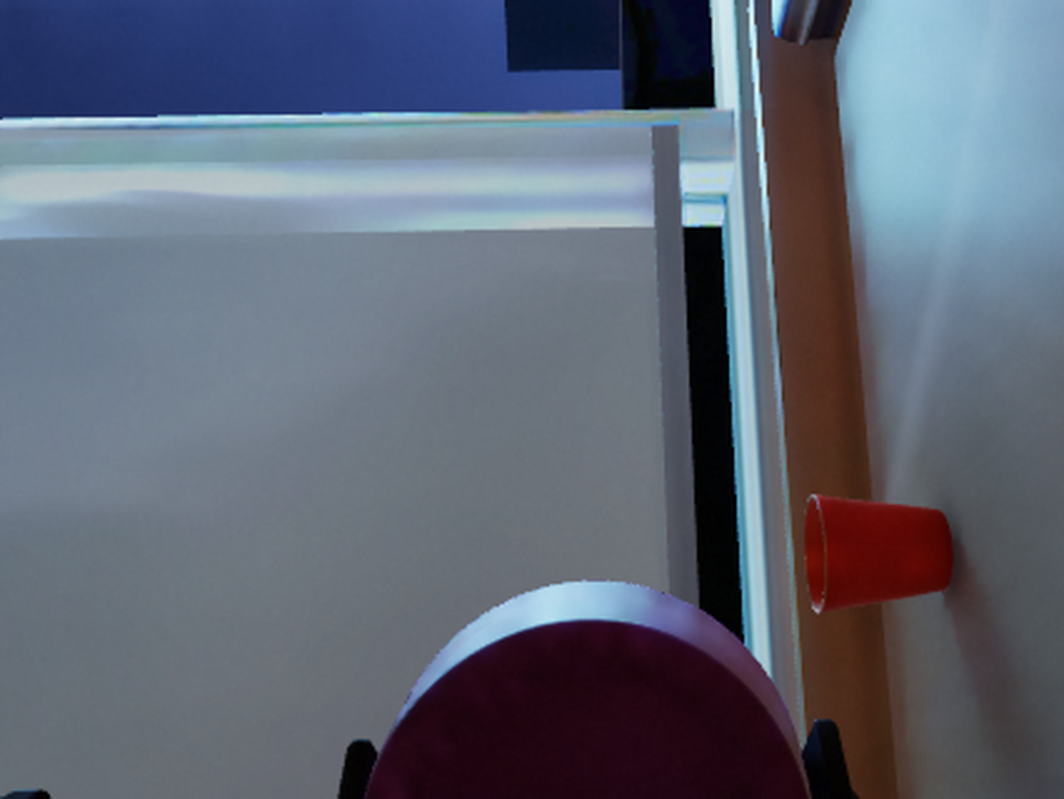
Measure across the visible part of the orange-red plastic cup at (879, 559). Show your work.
Real size ≈ 6.2 cm
Edges: (879, 502), (879, 601)
Size in pixels = 601 − 502 = 99 px
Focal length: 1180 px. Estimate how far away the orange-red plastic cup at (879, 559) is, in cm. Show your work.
Distance from the camera = focal length × real size ÷ size in pixels = 1180 × 6.2 ÷ 99 = 73.9 cm
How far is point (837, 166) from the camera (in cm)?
106.4
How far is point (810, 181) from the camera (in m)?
1.059
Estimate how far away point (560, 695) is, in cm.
13.7
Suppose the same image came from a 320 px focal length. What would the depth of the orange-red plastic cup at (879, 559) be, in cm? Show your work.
Distance from the camera = focal length × real size ÷ size in pixels = 320 × 6.2 ÷ 99 = 20.0 cm
